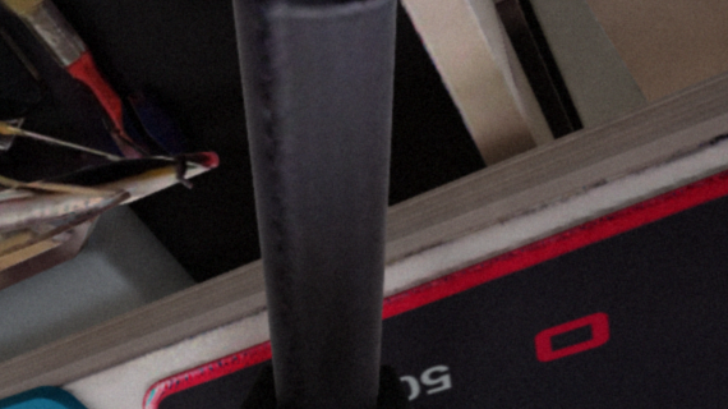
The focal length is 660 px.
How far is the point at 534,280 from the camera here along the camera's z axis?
161 millimetres

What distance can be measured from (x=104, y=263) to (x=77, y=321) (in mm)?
49

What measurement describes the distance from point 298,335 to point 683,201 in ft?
0.33

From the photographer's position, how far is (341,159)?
67mm

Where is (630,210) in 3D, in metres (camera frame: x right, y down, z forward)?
(0.059, 0.001, 0.148)

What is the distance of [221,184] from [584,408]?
0.733ft

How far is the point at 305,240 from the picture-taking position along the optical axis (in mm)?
73

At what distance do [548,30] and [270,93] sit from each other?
185mm

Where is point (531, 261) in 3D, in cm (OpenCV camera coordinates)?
(4.0, 1.3, 15.7)

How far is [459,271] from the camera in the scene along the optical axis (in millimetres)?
163

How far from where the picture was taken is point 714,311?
0.16m

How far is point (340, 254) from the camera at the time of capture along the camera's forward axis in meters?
0.07

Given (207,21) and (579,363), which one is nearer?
(579,363)

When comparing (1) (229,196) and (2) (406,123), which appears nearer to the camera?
(2) (406,123)

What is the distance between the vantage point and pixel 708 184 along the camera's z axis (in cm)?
14.2

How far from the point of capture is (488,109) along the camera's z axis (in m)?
0.18

